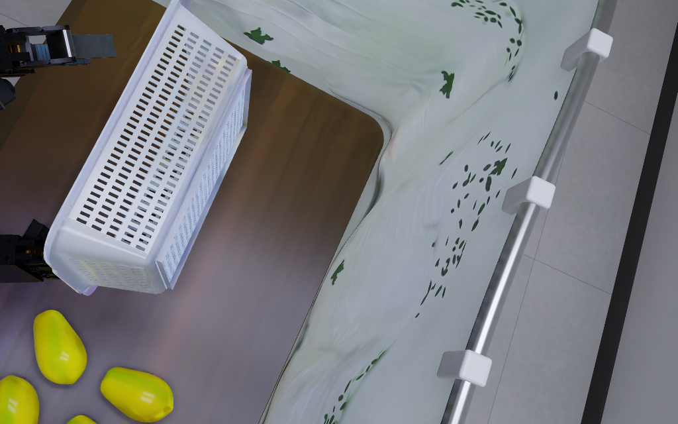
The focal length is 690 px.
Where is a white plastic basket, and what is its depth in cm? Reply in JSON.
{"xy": [219, 75], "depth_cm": 77.0}
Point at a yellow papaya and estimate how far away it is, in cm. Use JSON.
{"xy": [154, 393], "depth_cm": 101.2}
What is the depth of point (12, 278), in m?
0.927
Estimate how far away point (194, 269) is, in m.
1.132
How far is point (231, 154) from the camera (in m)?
0.945
